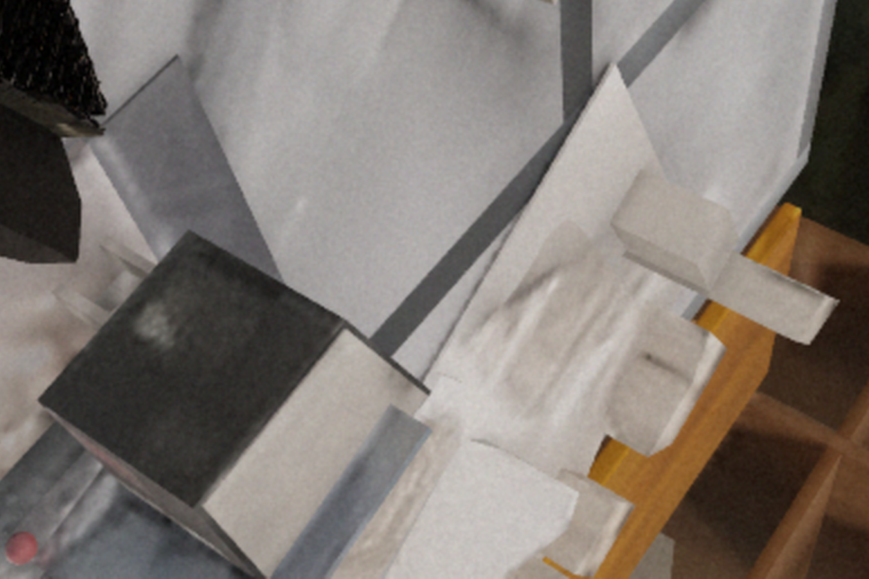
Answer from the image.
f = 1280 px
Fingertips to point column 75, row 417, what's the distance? About 14.7 inches.
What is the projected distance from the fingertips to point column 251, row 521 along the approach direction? About 14.3 inches.
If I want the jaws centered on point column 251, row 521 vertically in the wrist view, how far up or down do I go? 0.8 inches down.
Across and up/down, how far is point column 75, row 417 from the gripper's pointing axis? 6.5 inches left, then 0.9 inches up.
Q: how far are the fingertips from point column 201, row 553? About 17.2 inches.
